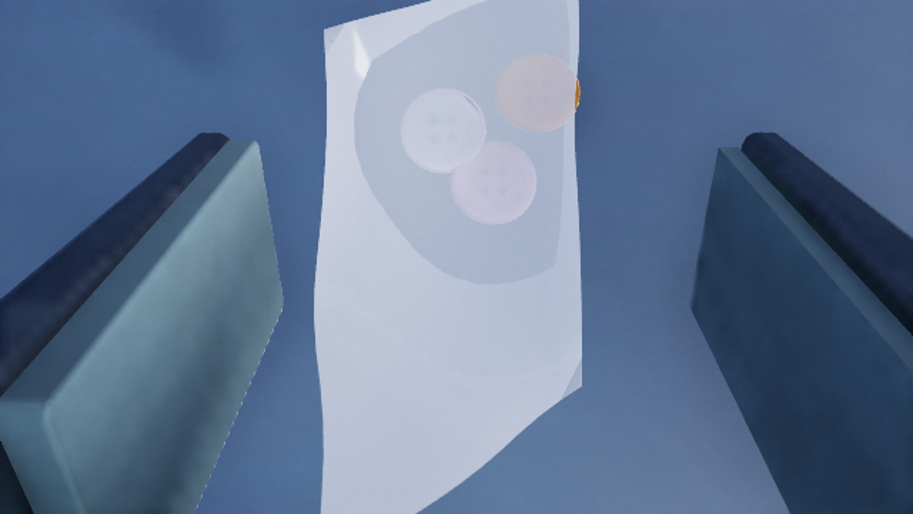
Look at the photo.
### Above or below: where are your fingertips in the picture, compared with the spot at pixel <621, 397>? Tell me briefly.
In the picture, the fingertips are above the spot at pixel <621, 397>.

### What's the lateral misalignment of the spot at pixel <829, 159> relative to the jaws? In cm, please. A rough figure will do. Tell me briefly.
Looks like 6 centimeters to the right.

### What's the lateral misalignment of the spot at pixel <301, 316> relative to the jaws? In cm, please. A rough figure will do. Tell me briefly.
Looks like 3 centimeters to the left.

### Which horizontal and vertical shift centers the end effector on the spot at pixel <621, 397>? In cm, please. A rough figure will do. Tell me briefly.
Roughly 2 centimeters to the right and 4 centimeters down.

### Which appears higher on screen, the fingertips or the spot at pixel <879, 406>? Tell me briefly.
In the picture, the fingertips appear higher than the spot at pixel <879, 406>.

